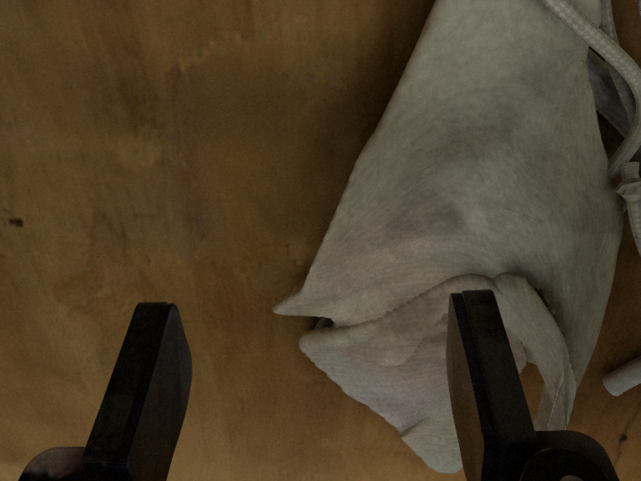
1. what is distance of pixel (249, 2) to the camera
Roughly 9.3 inches.
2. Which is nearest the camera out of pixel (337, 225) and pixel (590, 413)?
Pixel (337, 225).
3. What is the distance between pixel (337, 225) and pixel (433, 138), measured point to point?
Roughly 1.9 inches.
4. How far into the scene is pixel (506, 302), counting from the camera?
Roughly 10.3 inches.
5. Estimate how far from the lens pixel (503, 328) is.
Roughly 4.6 inches.
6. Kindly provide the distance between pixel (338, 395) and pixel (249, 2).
Roughly 8.4 inches.
